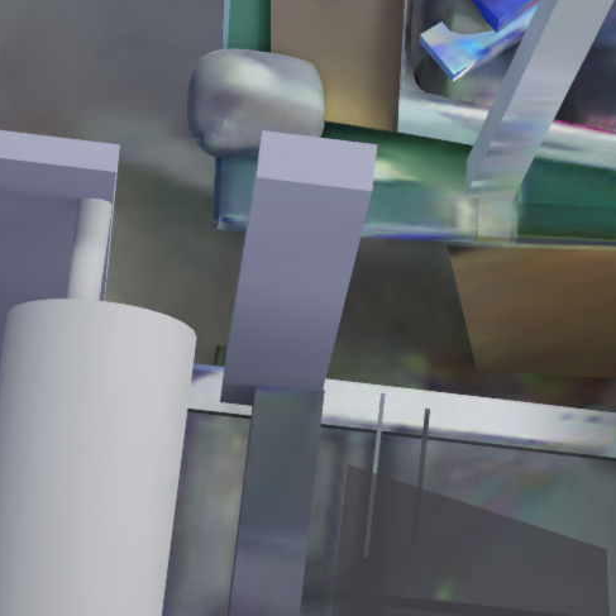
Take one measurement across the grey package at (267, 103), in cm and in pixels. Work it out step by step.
Real span ≈ 14.5 cm
Opposite edges: (187, 103), (323, 103)
Span in the image = 323 - 187 = 136 px
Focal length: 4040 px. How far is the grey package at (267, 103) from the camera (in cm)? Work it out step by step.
Depth = focal length · real span / span in the image = 4040 · 14.5 / 136 = 430.7 cm
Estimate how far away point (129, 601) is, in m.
3.443
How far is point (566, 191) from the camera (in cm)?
435.4
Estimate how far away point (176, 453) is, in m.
3.533
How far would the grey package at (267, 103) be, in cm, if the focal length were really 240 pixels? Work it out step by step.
Depth = focal length · real span / span in the image = 240 · 14.5 / 136 = 25.6 cm
